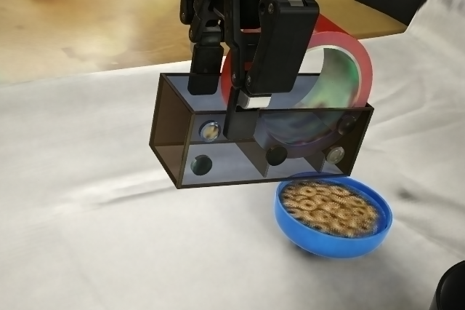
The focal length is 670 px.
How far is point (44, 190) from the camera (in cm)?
59.8
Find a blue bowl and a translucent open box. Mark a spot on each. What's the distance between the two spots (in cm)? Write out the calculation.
Blue bowl: at (309, 215), depth ≈ 55.6 cm
Translucent open box: at (307, 148), depth ≈ 48.0 cm
Difference in the image plane ≈ 5.1 cm
Depth difference = 55.6 - 48.0 = 7.6 cm
Distance = √(difference in the image plane² + depth difference²) = √(5.1² + 7.6²) = 9.2 cm
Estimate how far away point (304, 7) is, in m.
0.365
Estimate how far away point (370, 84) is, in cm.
47.6
